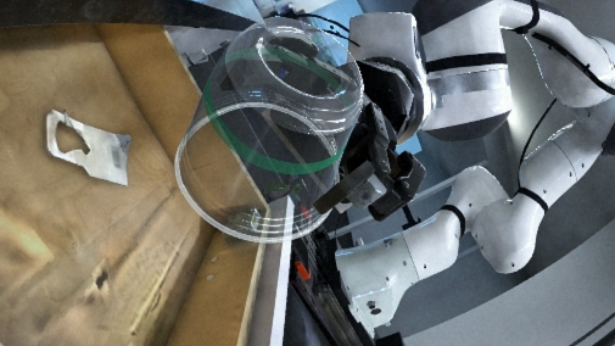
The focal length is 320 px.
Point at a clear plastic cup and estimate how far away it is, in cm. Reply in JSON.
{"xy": [297, 99], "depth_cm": 10.7}
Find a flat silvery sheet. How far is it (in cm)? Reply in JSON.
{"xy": [104, 167], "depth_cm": 27.6}
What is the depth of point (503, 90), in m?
0.27
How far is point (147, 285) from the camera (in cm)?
26.4
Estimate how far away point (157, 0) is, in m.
0.20
